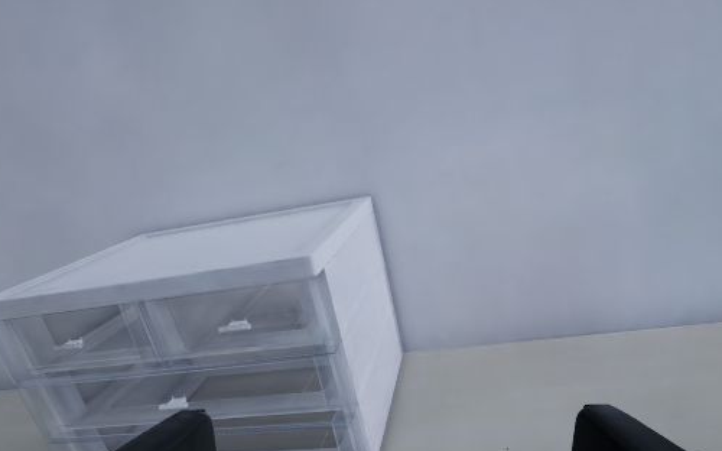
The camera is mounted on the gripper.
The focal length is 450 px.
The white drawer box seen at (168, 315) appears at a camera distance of 0.41 meters.
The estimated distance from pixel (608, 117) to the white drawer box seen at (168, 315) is 0.51 meters.
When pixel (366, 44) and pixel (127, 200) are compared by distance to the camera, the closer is pixel (366, 44).
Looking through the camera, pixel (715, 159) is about 0.49 meters away.
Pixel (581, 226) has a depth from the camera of 0.54 meters.
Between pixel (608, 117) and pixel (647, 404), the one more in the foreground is pixel (647, 404).
